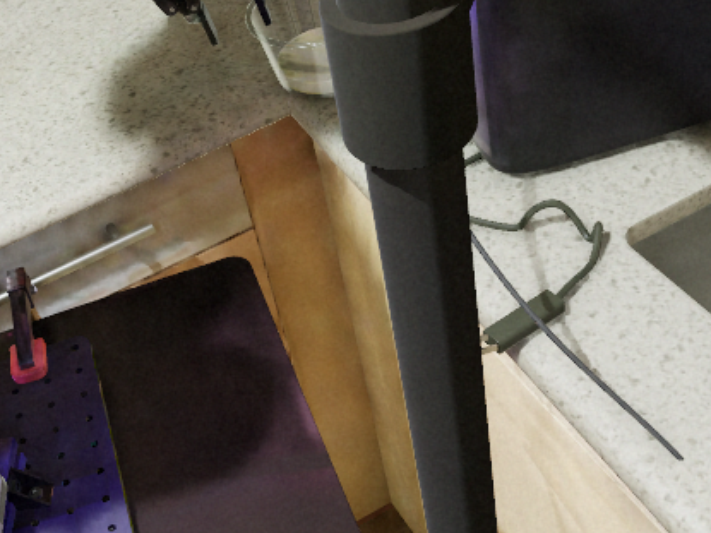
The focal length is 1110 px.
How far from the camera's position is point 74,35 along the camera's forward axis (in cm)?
120.2

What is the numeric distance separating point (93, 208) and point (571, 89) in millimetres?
464

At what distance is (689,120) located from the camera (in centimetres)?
92.4

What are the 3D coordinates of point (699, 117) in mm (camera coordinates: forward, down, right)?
(925, -120, 278)

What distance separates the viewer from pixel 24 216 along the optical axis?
3.258 feet

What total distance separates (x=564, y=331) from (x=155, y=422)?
30.4 centimetres

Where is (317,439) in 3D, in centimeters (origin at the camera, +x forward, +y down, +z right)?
(77.5, 12.2, -2.7)

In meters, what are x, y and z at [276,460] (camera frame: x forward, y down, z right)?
(0.767, 0.135, -0.055)

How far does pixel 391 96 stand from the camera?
12.93 inches

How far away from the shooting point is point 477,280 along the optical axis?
852 millimetres

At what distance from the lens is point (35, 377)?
0.833m

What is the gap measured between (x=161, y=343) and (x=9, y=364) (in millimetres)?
121

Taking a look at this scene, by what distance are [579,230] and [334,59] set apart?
0.561 metres

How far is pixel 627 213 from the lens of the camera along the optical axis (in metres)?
0.880

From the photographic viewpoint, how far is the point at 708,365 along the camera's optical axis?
30.07 inches

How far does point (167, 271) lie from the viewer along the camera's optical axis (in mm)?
1146
